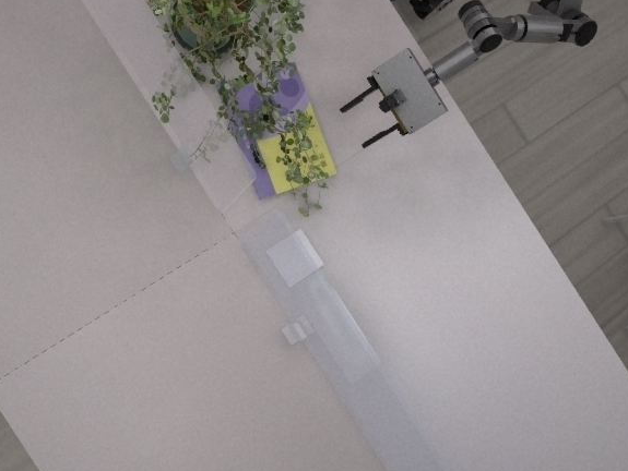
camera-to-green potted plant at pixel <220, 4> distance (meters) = 1.33
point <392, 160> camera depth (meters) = 1.74
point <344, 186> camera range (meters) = 1.70
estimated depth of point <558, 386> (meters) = 1.76
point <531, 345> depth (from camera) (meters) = 1.76
